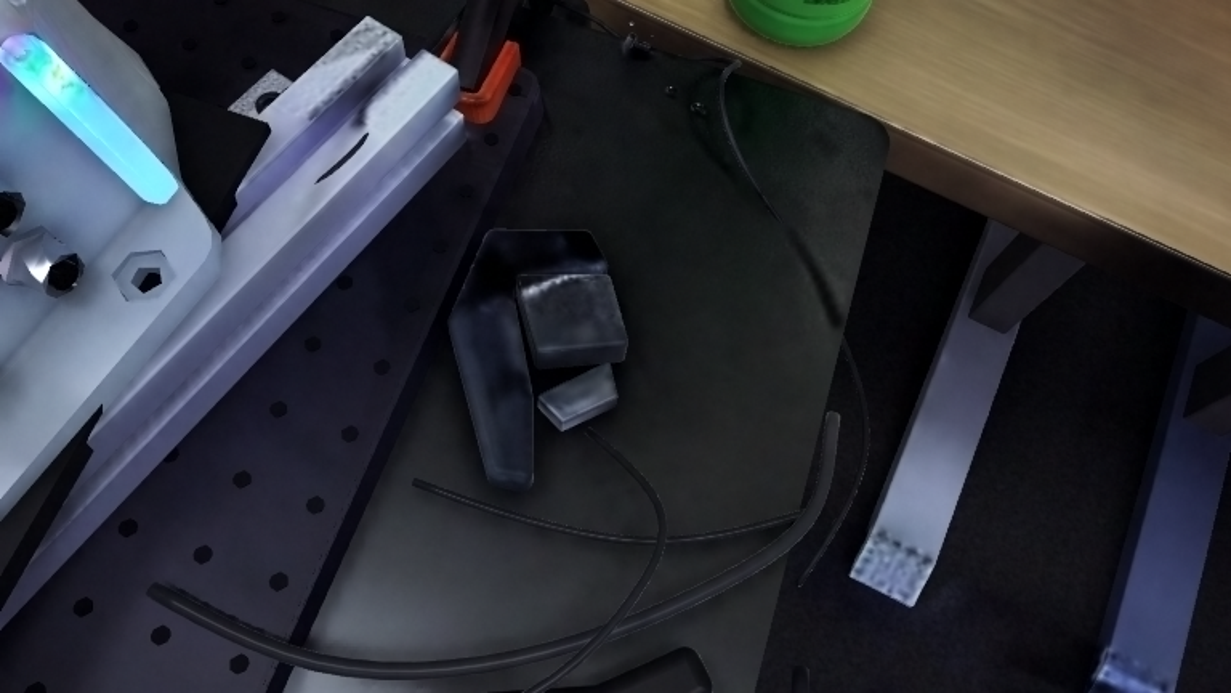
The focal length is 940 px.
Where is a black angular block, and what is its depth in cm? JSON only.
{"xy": [496, 393], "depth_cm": 31.9}
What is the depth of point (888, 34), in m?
0.425
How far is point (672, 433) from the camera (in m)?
0.335
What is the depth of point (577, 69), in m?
0.398
